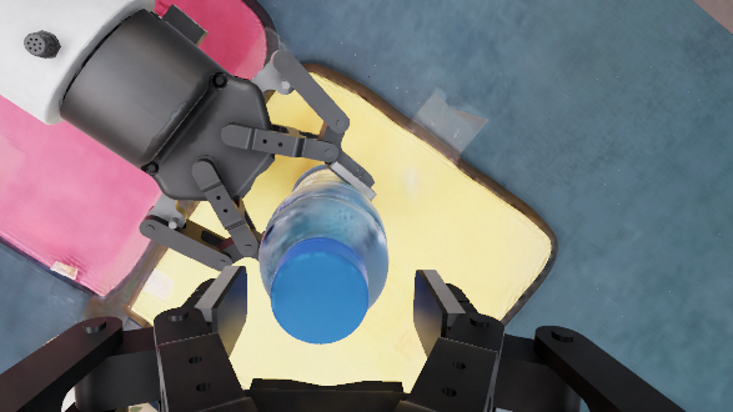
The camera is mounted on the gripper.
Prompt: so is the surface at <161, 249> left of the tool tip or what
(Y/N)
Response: Y

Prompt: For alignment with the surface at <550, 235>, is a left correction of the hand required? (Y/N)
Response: N

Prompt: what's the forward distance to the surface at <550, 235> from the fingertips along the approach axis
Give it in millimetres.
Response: Still 212 mm.

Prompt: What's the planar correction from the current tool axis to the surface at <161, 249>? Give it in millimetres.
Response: The alignment correction needed for the surface at <161, 249> in the gripper's own frame is 153 mm to the left and 51 mm down.

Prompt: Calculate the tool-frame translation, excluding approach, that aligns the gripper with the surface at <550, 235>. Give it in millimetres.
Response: Go 192 mm to the right and 39 mm down.

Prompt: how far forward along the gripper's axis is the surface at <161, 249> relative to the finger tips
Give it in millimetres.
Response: 210 mm in the pointing direction.

